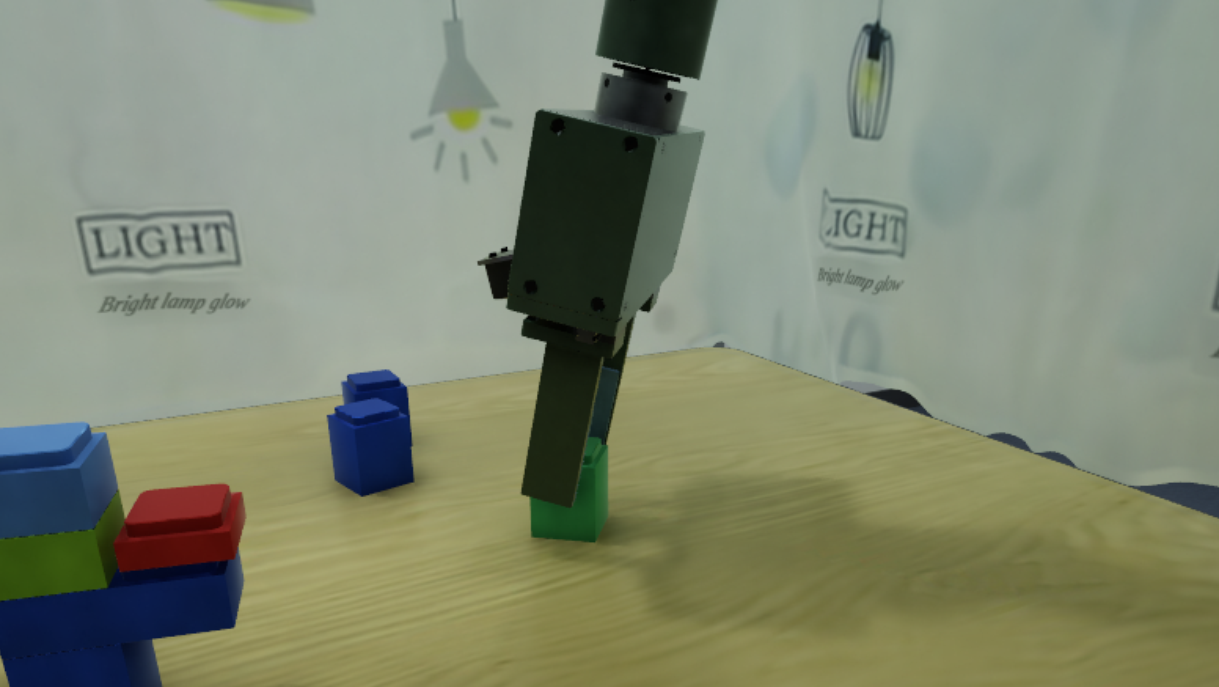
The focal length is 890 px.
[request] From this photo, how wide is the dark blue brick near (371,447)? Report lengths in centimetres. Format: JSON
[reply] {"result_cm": 4.4}
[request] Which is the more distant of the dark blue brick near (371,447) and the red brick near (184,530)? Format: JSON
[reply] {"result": "dark blue brick"}
